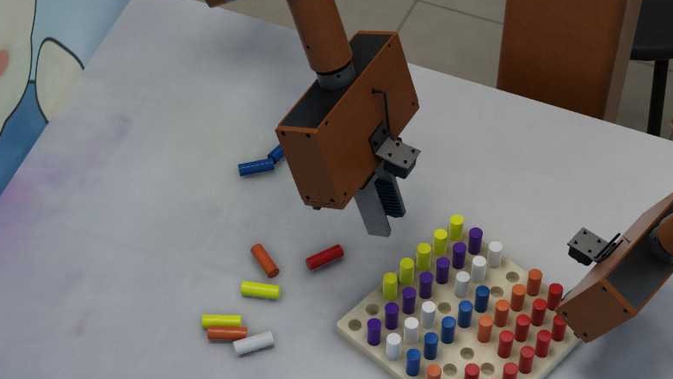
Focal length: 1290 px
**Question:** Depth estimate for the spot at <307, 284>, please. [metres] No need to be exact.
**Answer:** around 1.4 m

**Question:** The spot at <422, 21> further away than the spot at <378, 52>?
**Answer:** yes

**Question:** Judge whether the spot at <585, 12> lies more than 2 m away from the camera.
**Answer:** no

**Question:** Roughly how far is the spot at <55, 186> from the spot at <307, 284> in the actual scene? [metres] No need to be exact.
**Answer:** around 0.3 m

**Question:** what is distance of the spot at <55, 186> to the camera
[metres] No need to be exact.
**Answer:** around 1.5 m

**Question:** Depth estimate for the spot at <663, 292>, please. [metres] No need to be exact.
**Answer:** around 1.4 m

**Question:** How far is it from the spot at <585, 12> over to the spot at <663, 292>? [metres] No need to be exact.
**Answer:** around 0.3 m

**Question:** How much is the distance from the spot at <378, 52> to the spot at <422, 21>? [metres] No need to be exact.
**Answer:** around 1.6 m

